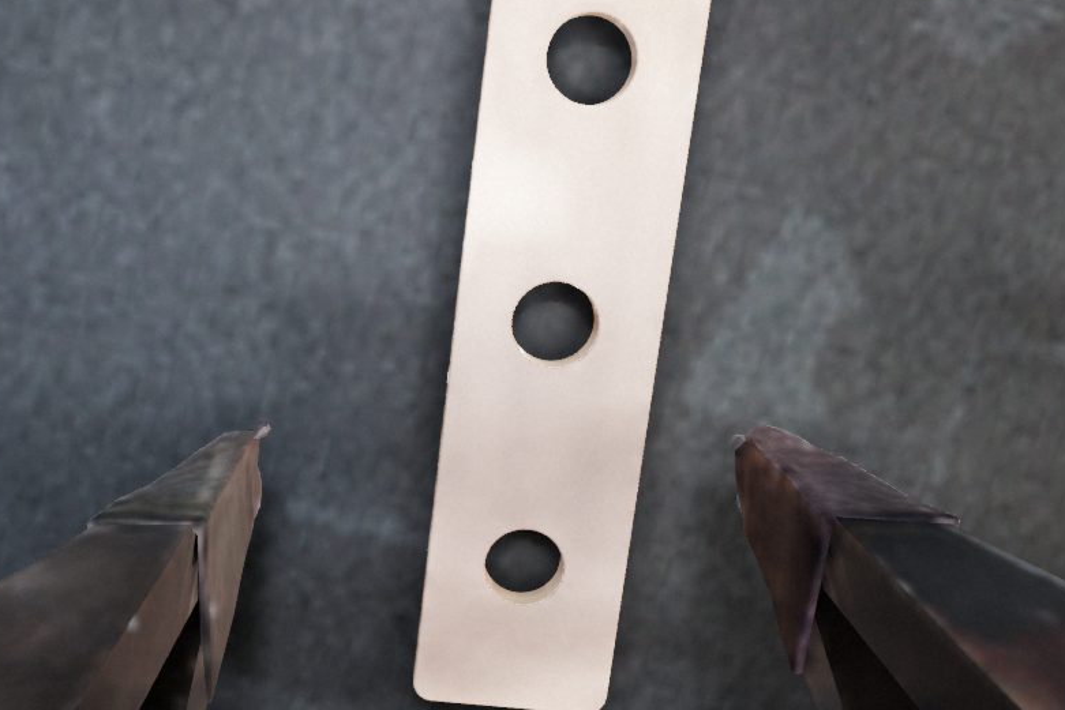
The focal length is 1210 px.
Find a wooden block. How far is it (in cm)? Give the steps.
Position in the image: (591, 177)
Endpoints: (456, 299), (662, 323)
Apparent size = sqrt((662 - 456)^2 + (323 - 299)^2) = 207 px
Physical size: about 2.8 cm
Depth = focal length * physical size / apparent size = 1210 * 2.8 / 207 = 16.4 cm
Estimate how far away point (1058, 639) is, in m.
0.099
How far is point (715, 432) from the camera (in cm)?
17.5
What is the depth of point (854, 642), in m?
0.131
